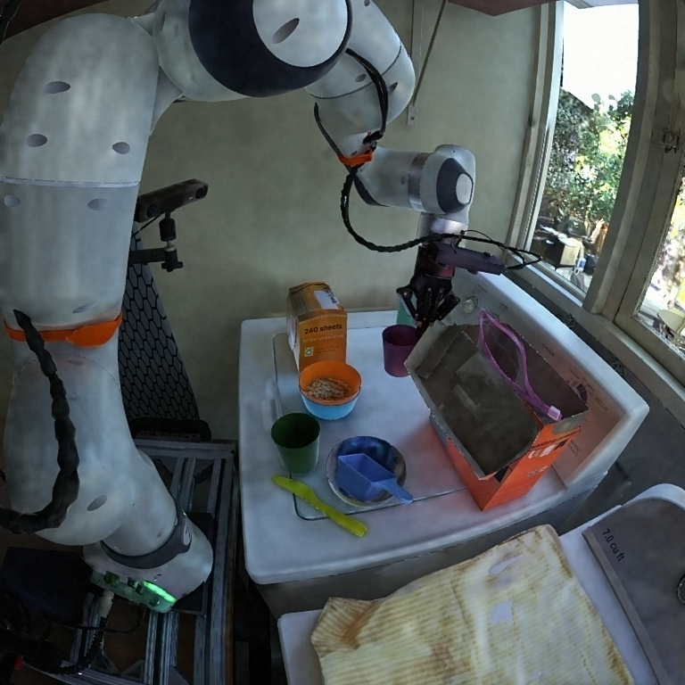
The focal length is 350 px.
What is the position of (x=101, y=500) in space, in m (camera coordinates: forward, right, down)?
(0.171, -0.152, 0.100)

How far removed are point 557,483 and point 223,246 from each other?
944mm

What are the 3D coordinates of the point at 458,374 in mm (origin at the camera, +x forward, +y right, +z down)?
(505, 171, 47)

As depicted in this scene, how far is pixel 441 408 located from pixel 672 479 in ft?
1.940

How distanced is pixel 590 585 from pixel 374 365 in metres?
0.637

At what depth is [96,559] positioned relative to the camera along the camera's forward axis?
13.21 inches

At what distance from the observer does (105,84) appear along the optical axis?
0.121m

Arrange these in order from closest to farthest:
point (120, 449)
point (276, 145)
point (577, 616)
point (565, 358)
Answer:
point (120, 449), point (577, 616), point (565, 358), point (276, 145)

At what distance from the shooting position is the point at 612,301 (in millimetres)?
711

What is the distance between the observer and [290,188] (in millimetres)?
832

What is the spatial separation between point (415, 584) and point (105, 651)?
0.494m

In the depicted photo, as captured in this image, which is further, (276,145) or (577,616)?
(276,145)

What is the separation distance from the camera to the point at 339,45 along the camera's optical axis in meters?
0.159

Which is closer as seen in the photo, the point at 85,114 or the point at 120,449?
the point at 85,114

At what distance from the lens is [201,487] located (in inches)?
23.66

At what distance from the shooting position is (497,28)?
0.639 metres

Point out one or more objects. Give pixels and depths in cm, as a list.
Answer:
- orange detergent box (493,431): 42.4 cm
- orange bowl (307,375): 69.4 cm
- blue scoop (360,482): 47.5 cm
- blue bowl (326,409): 62.9 cm
- green cup (301,430): 57.8 cm

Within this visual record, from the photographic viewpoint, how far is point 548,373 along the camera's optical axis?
483 millimetres
